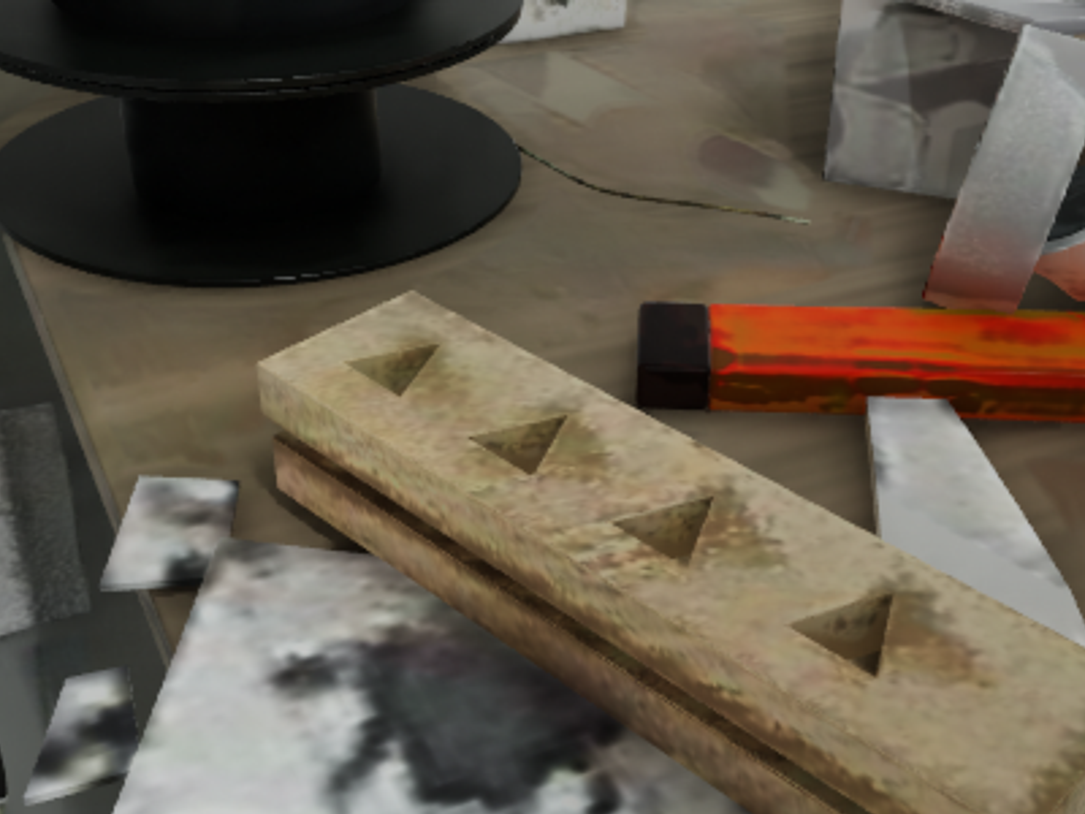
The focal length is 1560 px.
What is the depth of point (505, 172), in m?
0.61
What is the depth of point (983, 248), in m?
0.47
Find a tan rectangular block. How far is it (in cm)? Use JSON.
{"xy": [806, 725], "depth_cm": 29.8}
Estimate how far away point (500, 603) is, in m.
0.36
